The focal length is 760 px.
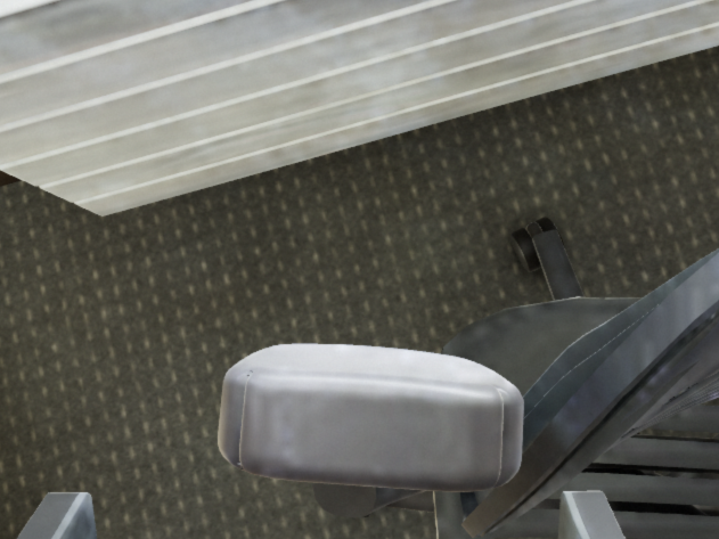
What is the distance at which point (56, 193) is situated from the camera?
30.97 inches

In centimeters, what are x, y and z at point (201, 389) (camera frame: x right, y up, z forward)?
(-21.0, -15.9, 102.1)

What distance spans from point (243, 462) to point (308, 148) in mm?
749

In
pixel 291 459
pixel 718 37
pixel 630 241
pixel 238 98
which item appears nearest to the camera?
pixel 291 459

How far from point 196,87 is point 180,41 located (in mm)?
81

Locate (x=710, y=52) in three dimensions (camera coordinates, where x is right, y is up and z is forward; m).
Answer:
(0.470, 0.290, 1.014)

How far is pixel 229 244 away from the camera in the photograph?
1.043m

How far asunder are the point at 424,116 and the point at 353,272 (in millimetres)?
260

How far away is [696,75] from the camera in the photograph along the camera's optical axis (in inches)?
39.84

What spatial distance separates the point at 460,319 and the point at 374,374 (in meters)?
0.888

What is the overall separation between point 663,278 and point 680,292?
2.956 feet

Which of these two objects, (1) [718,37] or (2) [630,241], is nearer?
(1) [718,37]

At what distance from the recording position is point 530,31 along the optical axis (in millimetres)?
690

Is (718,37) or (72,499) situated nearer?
(72,499)

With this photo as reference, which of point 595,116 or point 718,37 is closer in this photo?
point 718,37

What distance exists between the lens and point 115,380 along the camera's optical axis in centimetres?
103.4

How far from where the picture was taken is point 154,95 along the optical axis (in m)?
0.622

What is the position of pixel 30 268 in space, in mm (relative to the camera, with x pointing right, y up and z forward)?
(-456, 2, 1065)

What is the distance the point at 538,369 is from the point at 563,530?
43.4 centimetres

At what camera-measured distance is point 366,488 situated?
32.2 centimetres

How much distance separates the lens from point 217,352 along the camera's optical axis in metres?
1.025

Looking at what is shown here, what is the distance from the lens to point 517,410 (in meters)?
0.126

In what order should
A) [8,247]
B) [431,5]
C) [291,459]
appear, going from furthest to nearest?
[8,247] → [431,5] → [291,459]
